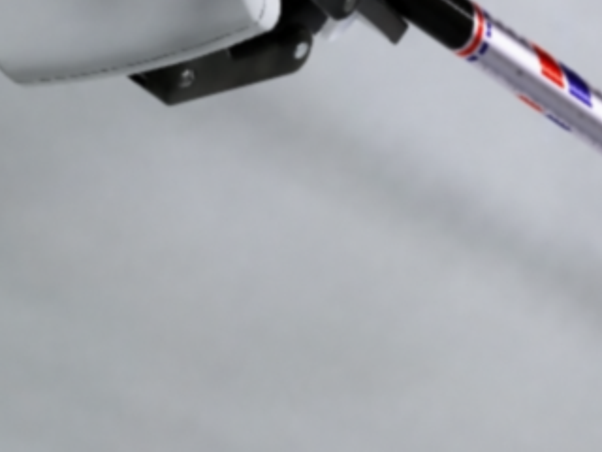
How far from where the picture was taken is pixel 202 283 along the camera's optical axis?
3.358 feet

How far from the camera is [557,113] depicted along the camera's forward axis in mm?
876

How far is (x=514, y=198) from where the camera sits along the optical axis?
1.022 meters

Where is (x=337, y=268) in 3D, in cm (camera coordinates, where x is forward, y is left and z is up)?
(102.2, -1.2, -1.4)

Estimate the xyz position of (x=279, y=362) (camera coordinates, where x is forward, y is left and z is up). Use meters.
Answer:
(1.020, 0.007, -0.045)

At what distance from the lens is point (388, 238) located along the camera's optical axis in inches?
40.26

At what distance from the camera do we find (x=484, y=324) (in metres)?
1.019

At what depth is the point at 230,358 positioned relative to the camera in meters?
1.021

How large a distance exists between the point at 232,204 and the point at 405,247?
5.9 centimetres

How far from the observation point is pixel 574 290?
40.10 inches

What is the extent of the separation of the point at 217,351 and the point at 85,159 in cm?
7.8

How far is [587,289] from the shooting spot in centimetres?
101.8

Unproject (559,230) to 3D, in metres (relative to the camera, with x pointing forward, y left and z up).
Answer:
(1.021, -0.086, -0.002)

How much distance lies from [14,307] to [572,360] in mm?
186

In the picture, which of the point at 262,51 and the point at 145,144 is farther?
the point at 145,144

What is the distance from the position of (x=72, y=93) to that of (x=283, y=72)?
0.219 metres

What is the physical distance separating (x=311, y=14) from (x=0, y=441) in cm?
25.1

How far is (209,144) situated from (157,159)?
0.060 feet

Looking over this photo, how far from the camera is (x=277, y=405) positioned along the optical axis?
3.343ft
